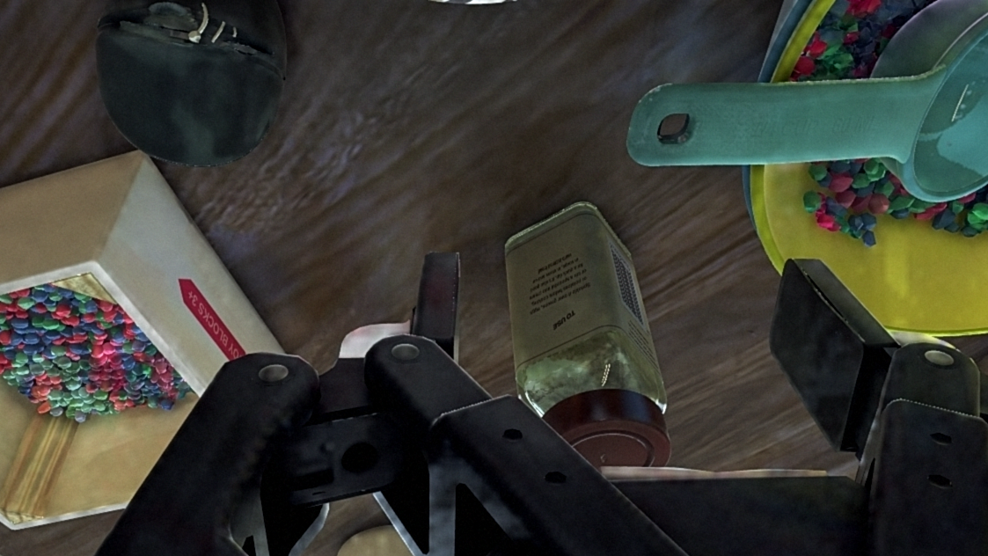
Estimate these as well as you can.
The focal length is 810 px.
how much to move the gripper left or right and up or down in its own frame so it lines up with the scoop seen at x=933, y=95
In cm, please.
right by 9.3 cm, up by 2.7 cm
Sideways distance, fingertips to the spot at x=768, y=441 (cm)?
right by 13.5 cm
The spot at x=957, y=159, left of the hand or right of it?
right
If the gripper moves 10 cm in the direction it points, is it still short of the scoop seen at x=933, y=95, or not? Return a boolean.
false
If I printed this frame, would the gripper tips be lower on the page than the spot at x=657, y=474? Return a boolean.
false
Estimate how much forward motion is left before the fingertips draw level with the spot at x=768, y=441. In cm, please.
approximately 21.1 cm
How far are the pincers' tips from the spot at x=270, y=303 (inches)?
approximately 8.8 in
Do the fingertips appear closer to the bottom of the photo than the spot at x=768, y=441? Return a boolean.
false
